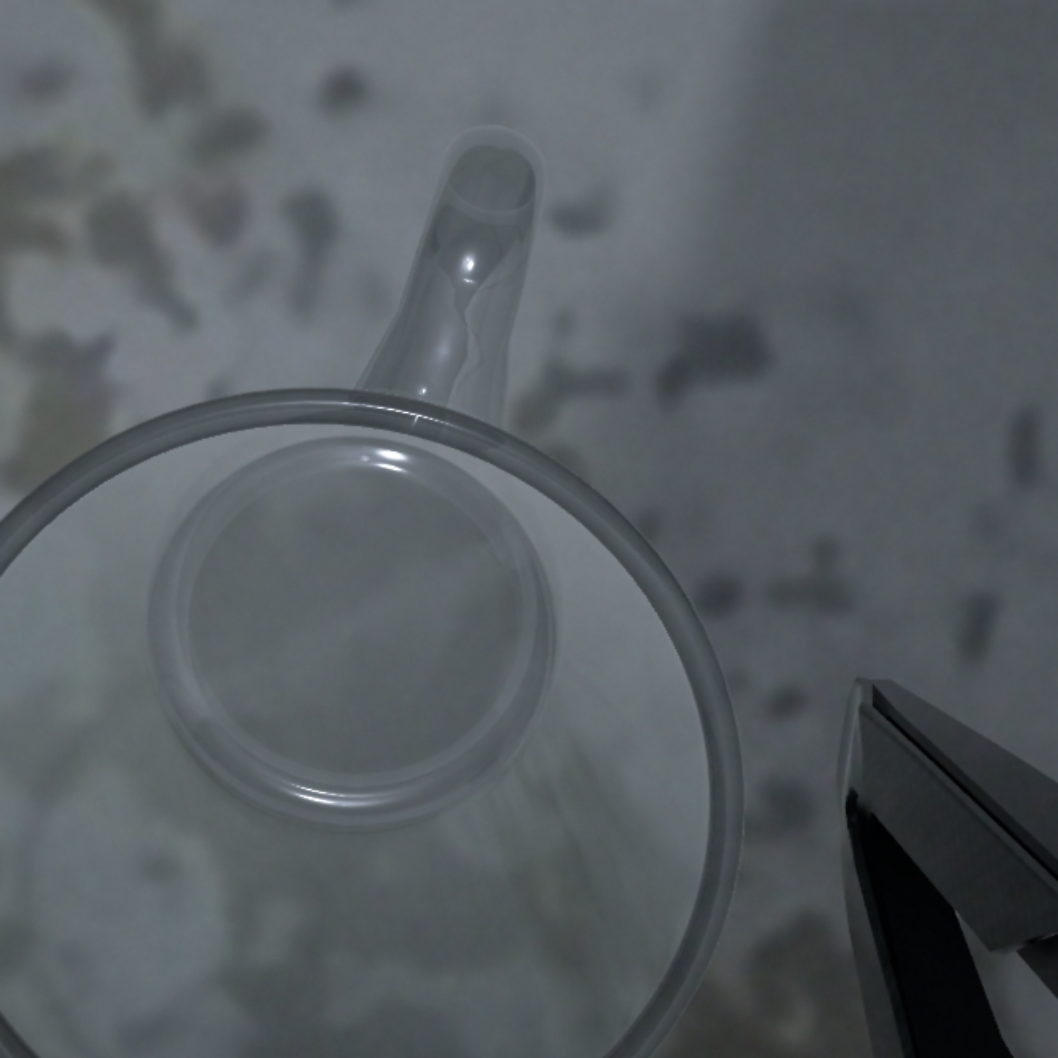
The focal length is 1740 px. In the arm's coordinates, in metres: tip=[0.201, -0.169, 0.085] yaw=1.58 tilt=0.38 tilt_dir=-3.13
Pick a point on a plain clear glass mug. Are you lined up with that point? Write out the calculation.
Plain clear glass mug: pixel (336, 897)
Going straight down, the gripper lands at: (380, 648)
Gap right in the picture: about -0.004 m
Gap up in the picture: about -0.025 m
Picture right, in the arm's axes = (cos(yaw), sin(yaw)) = (cos(1.58), sin(1.58)) = (-0.009, 1.000)
Picture up, in the arm's axes = (-sin(yaw), cos(yaw)) = (-1.000, -0.009)
Move = gap right * picture right + gap up * picture up = -0.004 * (-0.009, 1.000) + (-0.025) * (-1.000, -0.009) = (0.025, -0.004) m
Target = tip + move = (0.201, -0.169) + (0.025, -0.004) = (0.226, -0.173) m
Distance to move = sqrt(0.025^2 + (-0.004)^2) = 0.025 m
Lined up (within 0.02 m)? 0.025 >= 0.02, so no
